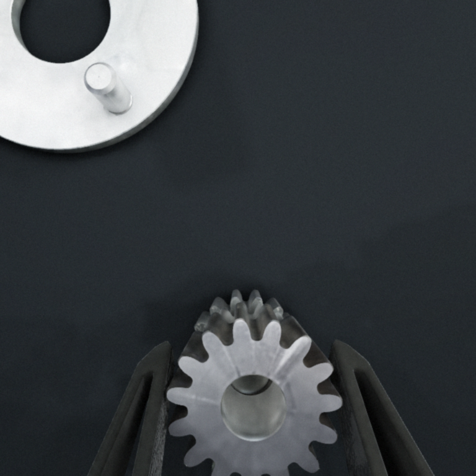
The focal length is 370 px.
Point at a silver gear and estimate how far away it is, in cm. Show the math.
Pixel: (267, 418)
Endpoints: (166, 389), (335, 389)
Size in pixels = 335 - 166 = 169 px
Actual size ≈ 4.1 cm
Distance = focal length × actual size / size in pixels = 370 × 4.1 / 169 = 9.0 cm
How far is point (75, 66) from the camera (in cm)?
18.2
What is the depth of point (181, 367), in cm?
8.7
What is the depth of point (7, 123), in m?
0.18
